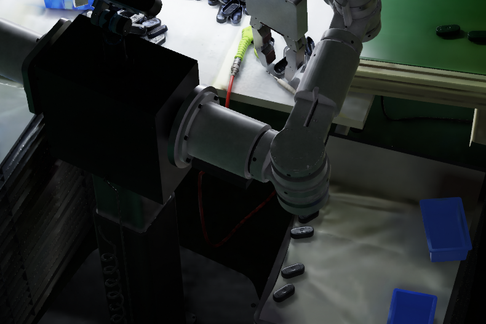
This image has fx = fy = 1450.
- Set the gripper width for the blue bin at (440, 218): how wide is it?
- I'd say 0.10 m.
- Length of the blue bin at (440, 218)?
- 0.15 m or so.
